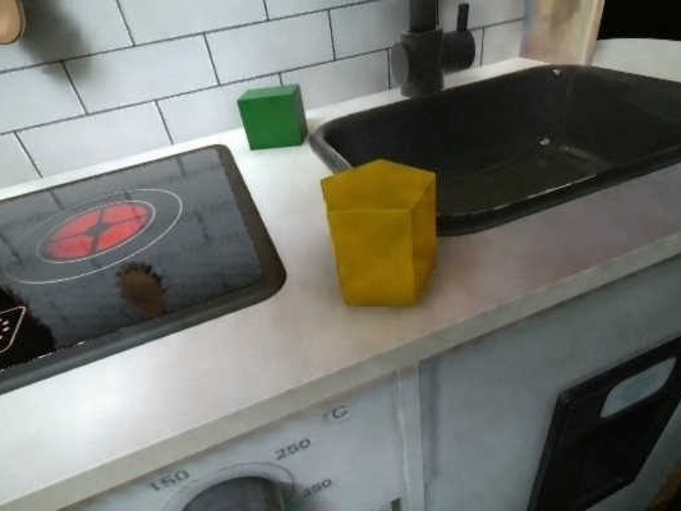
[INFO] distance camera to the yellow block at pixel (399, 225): 12.7 cm
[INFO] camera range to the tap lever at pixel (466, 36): 33.4 cm
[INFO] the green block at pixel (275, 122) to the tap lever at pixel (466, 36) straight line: 17.8 cm
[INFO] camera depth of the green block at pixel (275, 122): 28.5 cm
